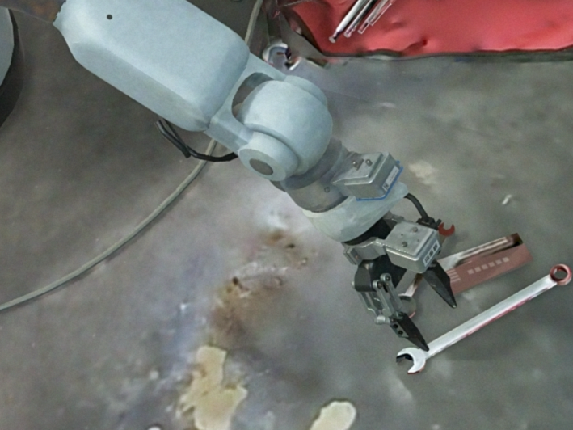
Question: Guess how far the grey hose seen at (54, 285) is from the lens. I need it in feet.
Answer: Approximately 7.8 feet

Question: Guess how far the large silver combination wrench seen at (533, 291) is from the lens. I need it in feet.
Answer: Approximately 7.6 feet

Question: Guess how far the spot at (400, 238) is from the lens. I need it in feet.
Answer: Approximately 7.1 feet

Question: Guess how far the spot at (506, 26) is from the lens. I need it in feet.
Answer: Approximately 8.3 feet

